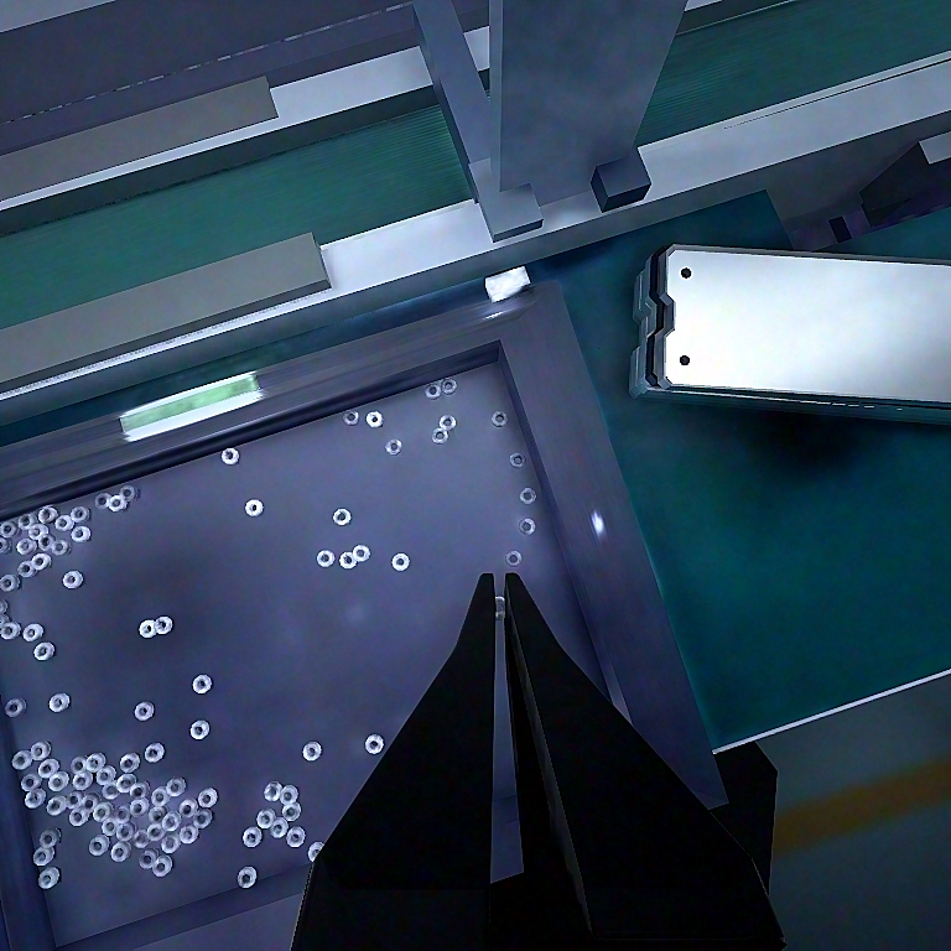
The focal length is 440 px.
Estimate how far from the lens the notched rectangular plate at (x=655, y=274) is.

15.9 centimeters

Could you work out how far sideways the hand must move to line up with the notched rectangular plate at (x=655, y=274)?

right: 5.9 centimeters

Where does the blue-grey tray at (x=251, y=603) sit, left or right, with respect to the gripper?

left

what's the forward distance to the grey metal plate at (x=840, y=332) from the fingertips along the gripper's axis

7.3 centimeters

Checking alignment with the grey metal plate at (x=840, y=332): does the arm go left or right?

right

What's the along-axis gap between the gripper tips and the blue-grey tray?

2.9 centimeters

